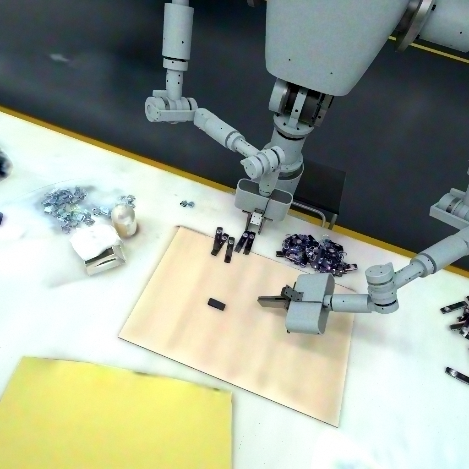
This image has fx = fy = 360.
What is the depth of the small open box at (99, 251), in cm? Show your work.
Physical size ~ 12.6 cm
Edges: (90, 226), (106, 269)
Size in pixels = sqrt((106 - 90)**2 + (269 - 226)**2) = 46 px
Depth = focal length * physical size / size in pixels = 360 * 12.6 / 46 = 98.6 cm
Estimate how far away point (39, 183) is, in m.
1.152
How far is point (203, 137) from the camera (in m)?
2.489
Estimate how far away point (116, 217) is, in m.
1.014
